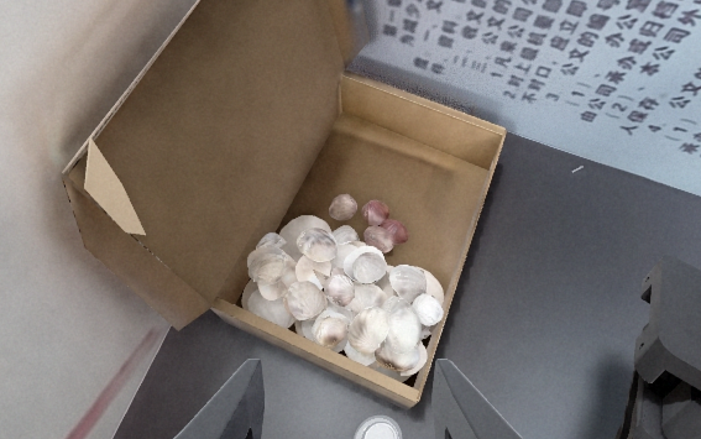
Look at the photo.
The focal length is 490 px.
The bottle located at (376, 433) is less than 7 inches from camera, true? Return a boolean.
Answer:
false
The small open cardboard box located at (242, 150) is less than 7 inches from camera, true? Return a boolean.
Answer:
false
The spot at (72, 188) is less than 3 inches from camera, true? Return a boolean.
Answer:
false
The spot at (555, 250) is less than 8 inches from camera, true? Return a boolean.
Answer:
false
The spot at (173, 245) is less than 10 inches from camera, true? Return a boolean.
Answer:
true
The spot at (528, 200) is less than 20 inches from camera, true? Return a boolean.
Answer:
true
